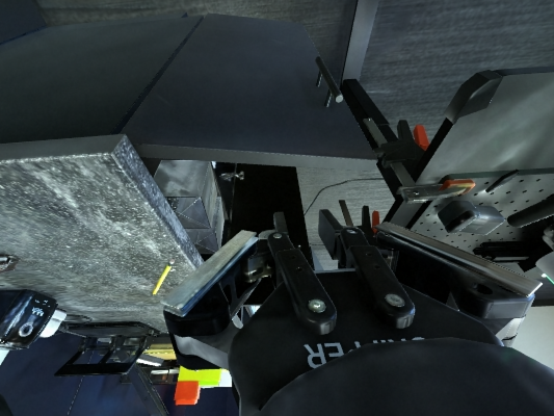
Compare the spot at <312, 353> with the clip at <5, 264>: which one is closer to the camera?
The spot at <312, 353>.
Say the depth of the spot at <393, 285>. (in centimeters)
8.1 centimeters.
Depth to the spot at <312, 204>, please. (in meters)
1.576 meters.
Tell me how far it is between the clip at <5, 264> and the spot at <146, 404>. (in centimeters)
60.4 centimeters.
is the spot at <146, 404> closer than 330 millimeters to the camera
No.
